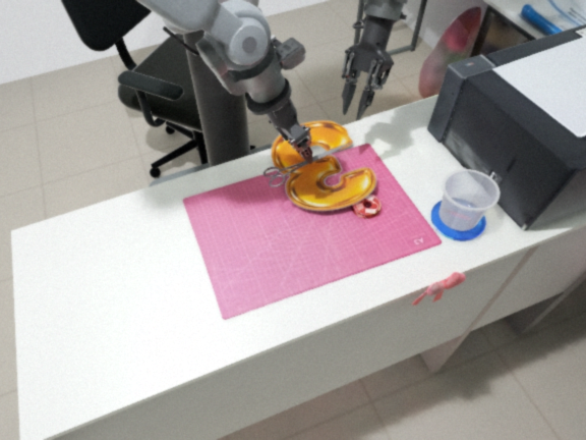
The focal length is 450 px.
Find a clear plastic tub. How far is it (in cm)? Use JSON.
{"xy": [460, 209], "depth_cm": 84.2}
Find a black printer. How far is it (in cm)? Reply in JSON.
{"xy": [542, 149], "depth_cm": 78.5}
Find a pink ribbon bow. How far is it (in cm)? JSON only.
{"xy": [451, 283], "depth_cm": 82.3}
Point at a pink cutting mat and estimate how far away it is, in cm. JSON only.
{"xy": [235, 249], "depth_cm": 90.3}
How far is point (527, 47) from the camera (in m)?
0.944
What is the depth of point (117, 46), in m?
1.827
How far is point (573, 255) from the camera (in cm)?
103.5
